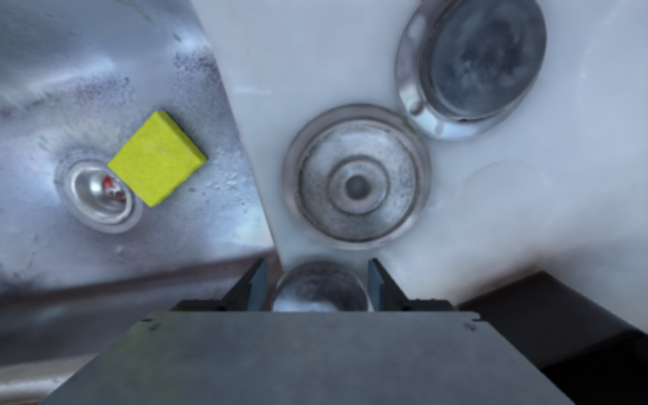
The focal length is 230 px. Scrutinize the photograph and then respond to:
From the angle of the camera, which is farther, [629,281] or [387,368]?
[629,281]

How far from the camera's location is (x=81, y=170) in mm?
321

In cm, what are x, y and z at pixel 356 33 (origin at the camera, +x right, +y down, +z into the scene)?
(1.9, -10.2, 13.6)

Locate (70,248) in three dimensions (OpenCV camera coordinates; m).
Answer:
(-0.405, 0.074, 0.360)

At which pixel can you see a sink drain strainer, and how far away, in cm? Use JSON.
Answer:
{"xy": [108, 203], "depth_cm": 36.5}

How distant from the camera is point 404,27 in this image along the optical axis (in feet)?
0.44

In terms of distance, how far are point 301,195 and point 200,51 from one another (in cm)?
22.1

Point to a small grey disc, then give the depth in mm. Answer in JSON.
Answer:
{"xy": [481, 41], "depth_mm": 116}

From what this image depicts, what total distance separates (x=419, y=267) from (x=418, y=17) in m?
0.18

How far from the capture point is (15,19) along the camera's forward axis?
191 mm

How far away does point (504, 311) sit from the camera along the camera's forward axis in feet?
0.59

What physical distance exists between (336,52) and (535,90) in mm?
131

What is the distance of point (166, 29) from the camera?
0.764 ft

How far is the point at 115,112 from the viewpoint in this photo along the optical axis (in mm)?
285

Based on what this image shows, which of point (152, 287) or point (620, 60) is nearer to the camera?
point (620, 60)

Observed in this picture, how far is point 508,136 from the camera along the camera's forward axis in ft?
0.51

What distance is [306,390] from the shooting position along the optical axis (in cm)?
6.7

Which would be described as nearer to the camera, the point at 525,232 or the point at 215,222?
the point at 525,232

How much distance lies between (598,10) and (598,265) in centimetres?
19.0
